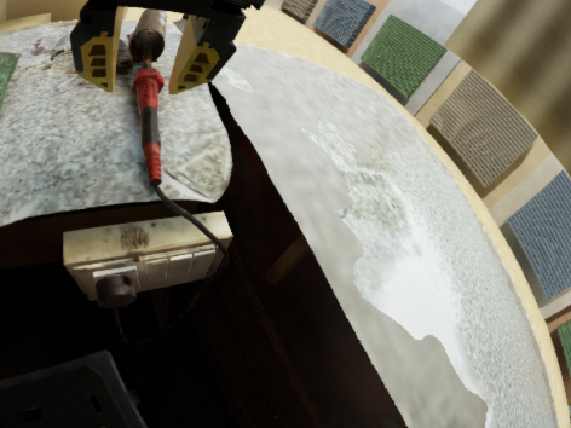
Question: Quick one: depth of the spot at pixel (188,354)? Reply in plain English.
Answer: I'd estimate 71.1 centimetres.

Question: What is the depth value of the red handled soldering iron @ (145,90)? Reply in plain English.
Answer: It's about 17.8 centimetres away.

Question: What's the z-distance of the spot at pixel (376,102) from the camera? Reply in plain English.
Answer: Approximately 57.8 centimetres.

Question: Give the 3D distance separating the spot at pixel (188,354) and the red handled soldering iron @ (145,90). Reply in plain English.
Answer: It comes to 80.5 centimetres.

